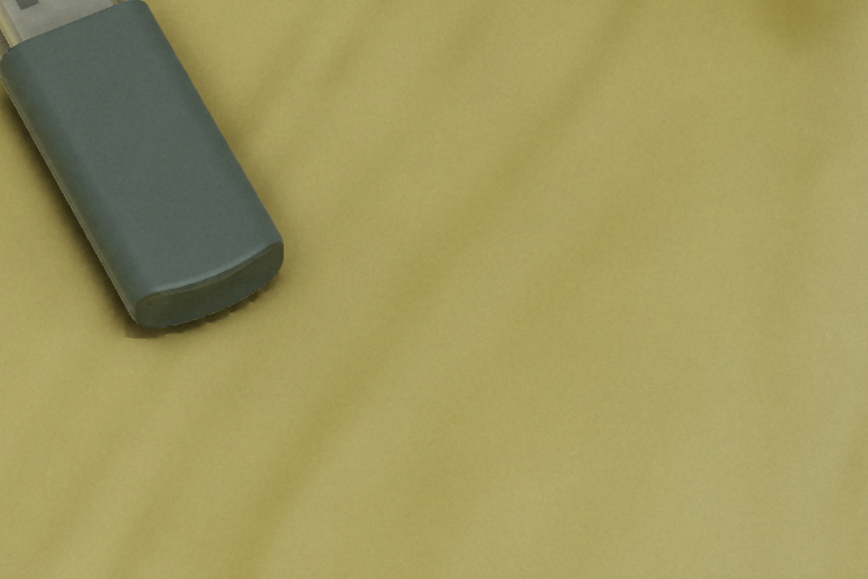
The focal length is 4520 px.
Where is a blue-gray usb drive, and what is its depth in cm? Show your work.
Pixel: (182, 230)
Opposite edges: (68, 205), (217, 123)
Size in pixels = √((217 − 68)² + (205 − 123)²) = 170 px
True size ≈ 1.9 cm
Depth = focal length × true size / size in pixels = 4520 × 1.9 / 170 = 50.5 cm
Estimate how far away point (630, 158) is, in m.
0.517
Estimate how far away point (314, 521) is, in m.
0.492
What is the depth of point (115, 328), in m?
0.505
